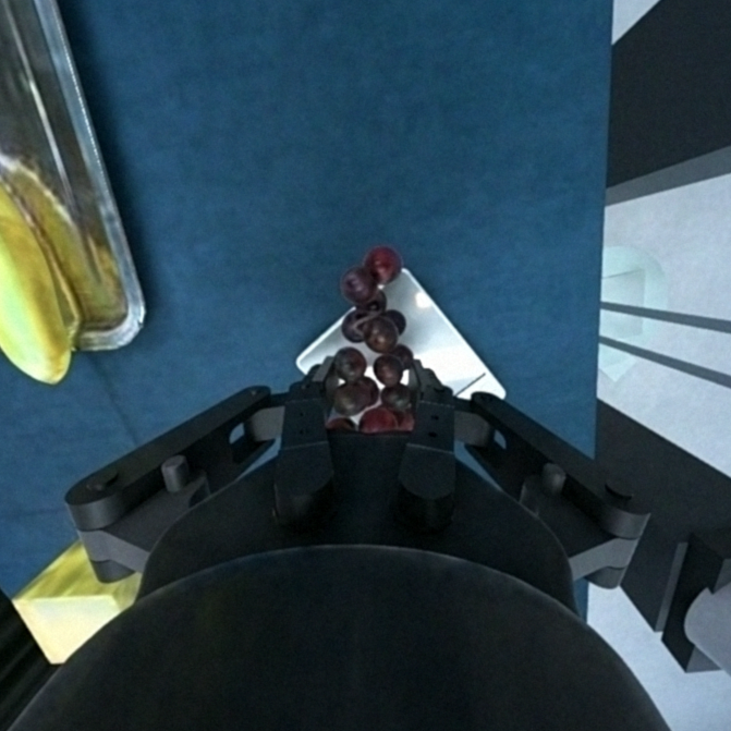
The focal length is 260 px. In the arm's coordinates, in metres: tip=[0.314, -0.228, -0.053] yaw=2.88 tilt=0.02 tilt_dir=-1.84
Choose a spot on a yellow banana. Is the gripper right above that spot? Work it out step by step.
Yellow banana: pixel (20, 325)
Going straight down, the gripper lands at: (374, 356)
Gap right in the picture: about -0.212 m
Gap up in the picture: about 0.020 m
Picture right, in the arm's axes = (cos(yaw), sin(yaw)) = (cos(2.88), sin(2.88)) = (-0.966, 0.259)
Picture up, in the arm's axes = (-sin(yaw), cos(yaw)) = (-0.259, -0.966)
Move = gap right * picture right + gap up * picture up = -0.212 * (-0.966, 0.259) + 0.020 * (-0.259, -0.966) = (0.200, -0.074) m
New position = tip + move = (0.314, -0.228) + (0.200, -0.074) = (0.514, -0.302) m
Distance to move = sqrt(0.200^2 + (-0.074)^2) = 0.213 m
Lined up (within 0.02 m)? 0.213 >= 0.02, so no
